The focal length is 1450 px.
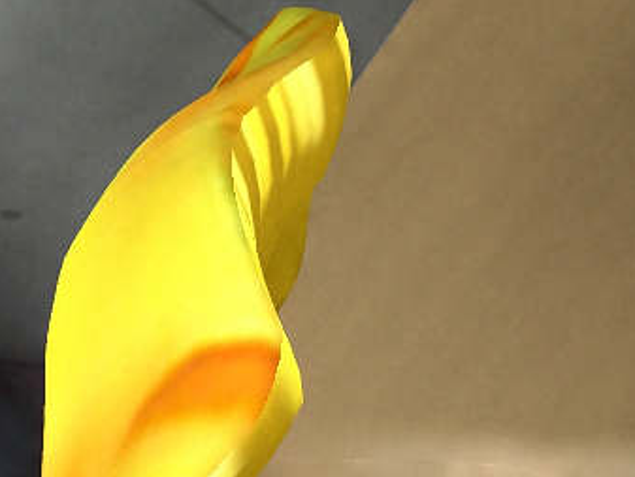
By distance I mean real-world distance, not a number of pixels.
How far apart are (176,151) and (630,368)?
41.6 centimetres

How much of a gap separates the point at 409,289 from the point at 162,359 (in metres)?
0.42

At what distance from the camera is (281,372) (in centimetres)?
15.1

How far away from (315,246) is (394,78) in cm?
7.2

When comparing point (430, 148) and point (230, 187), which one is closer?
point (230, 187)

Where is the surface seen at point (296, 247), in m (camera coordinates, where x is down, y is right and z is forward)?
(0.002, -0.004, 0.305)

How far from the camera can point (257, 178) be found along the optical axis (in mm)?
195

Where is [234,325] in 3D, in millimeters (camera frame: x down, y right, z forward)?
(9, -9, 153)

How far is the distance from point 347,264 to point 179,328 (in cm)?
41.4

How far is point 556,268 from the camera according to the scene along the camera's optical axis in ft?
1.88

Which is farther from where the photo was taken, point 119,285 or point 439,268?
point 439,268

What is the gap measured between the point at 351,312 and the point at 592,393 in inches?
3.98

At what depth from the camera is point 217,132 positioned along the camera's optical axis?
184 mm

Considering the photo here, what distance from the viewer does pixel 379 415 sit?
577 mm

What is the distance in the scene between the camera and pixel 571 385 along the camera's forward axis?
0.58m

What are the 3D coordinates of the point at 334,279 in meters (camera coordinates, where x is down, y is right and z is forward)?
(0.016, 0.007, 0.572)

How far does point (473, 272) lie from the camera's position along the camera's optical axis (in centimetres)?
57.2

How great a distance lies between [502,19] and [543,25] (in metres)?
0.02

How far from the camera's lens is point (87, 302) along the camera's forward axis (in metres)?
0.19

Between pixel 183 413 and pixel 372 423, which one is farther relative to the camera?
pixel 372 423

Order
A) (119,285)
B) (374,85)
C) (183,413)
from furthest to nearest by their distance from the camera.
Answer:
(374,85)
(119,285)
(183,413)

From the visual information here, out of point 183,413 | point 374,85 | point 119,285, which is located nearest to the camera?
point 183,413

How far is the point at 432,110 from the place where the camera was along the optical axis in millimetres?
566
